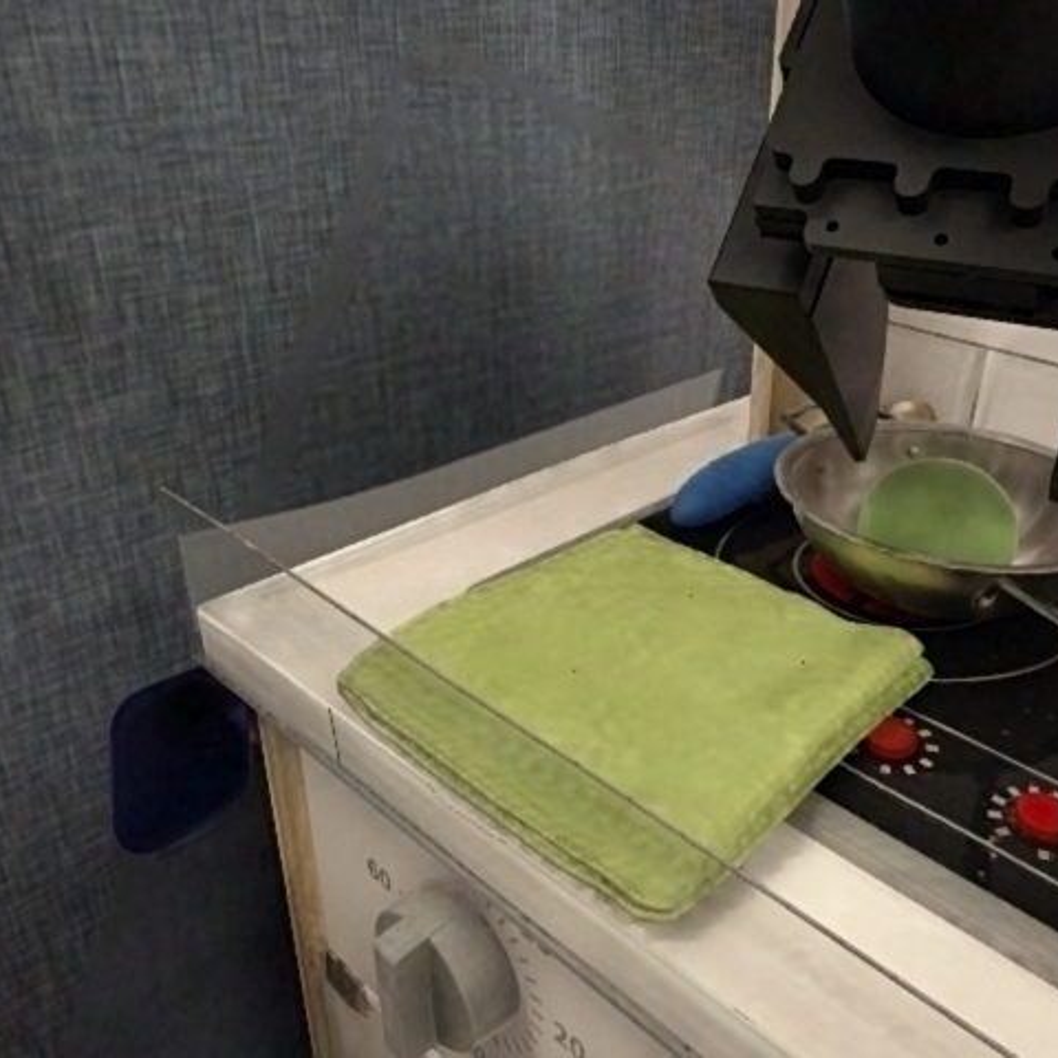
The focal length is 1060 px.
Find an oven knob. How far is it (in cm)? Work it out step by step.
Pixel: (430, 951)
Edge pixels: (435, 877), (456, 1051)
Span in the image = √((456 − 435)² + (1051 − 877)²) = 175 px
Real span ≈ 4.1 cm
Depth = focal length × real span / span in the image = 1060 × 4.1 / 175 = 24.8 cm
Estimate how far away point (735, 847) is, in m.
0.205
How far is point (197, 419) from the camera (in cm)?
35.9
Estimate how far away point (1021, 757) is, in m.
0.239
